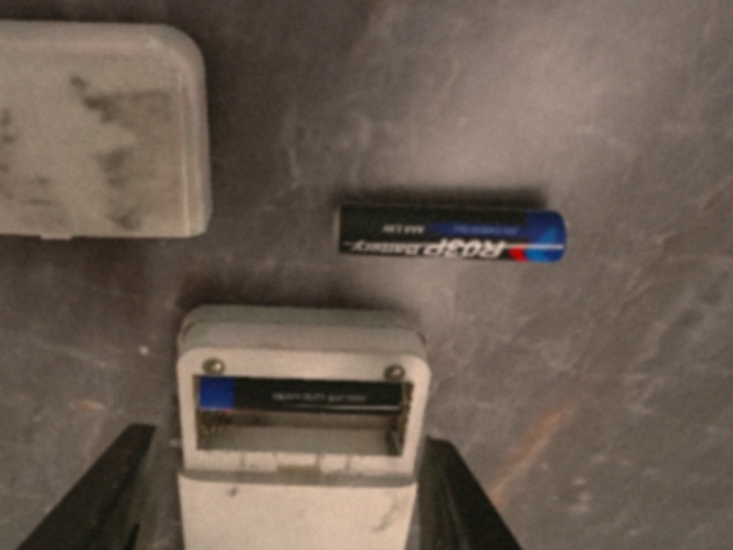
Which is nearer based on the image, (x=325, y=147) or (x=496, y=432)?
(x=325, y=147)

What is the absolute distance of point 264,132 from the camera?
92 millimetres

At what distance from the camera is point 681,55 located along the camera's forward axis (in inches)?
3.64

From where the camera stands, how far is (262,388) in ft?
0.360

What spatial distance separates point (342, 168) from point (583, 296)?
0.201 ft

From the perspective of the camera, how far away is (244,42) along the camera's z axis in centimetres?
8.2

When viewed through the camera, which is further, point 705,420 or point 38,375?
point 705,420

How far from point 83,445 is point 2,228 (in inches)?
2.86

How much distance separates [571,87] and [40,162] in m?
0.094

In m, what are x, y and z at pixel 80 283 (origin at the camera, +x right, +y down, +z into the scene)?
(-0.062, 0.001, 0.107)

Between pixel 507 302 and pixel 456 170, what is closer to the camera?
pixel 456 170

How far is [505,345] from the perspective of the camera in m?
0.129

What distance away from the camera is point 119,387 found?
0.126 meters

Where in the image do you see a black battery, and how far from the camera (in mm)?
[291, 400], 111 mm

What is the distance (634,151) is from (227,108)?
77 mm

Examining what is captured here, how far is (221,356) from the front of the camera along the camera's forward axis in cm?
10.6

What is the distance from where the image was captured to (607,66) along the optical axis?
9.2 centimetres

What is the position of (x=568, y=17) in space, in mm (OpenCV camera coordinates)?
(33, -44, 86)
